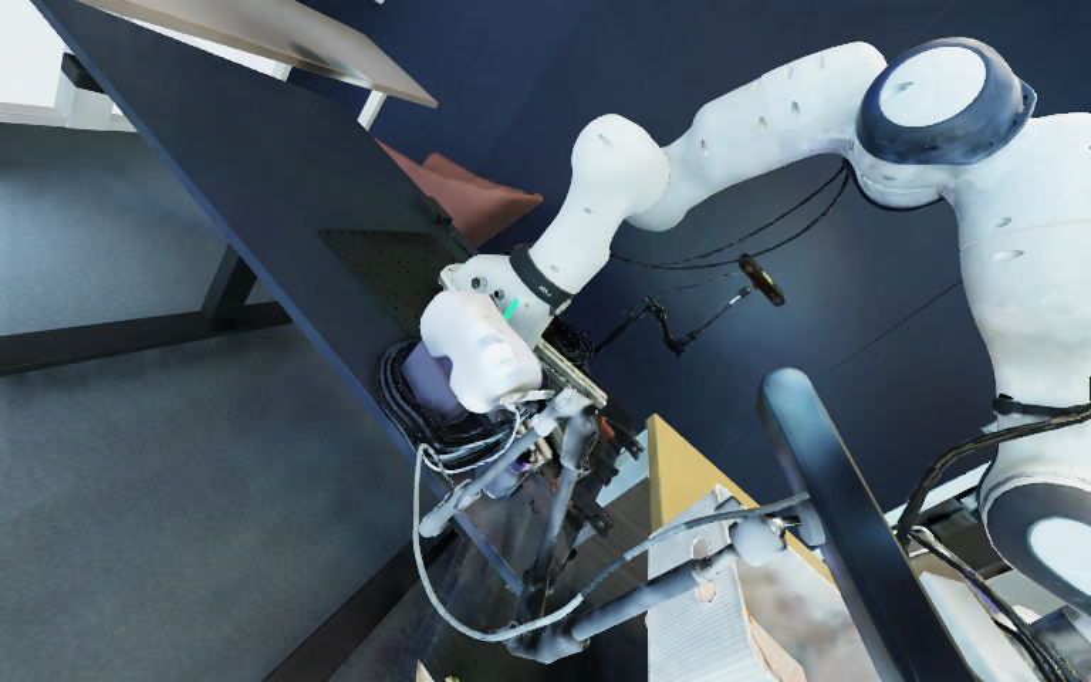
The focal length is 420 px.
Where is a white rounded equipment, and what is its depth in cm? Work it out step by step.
Position in the image: (452, 351)
Endpoints: (427, 308), (499, 409)
Apparent span = √((499 − 427)² + (409 − 308)²) = 124 px
Actual span ≈ 16.9 cm
Distance = focal length × actual span ÷ apparent span = 420 × 16.9 ÷ 124 = 57.2 cm
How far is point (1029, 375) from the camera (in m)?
0.424
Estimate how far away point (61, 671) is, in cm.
68.9
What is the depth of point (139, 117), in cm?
60.8
